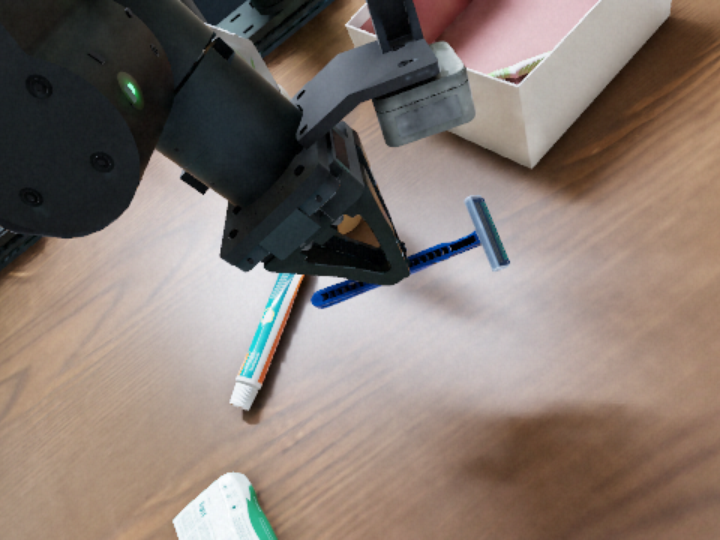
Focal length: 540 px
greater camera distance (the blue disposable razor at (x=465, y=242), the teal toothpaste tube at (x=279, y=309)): the teal toothpaste tube
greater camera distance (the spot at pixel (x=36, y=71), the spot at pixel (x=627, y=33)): the spot at pixel (x=627, y=33)
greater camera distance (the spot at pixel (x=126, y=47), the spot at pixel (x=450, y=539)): the spot at pixel (x=450, y=539)
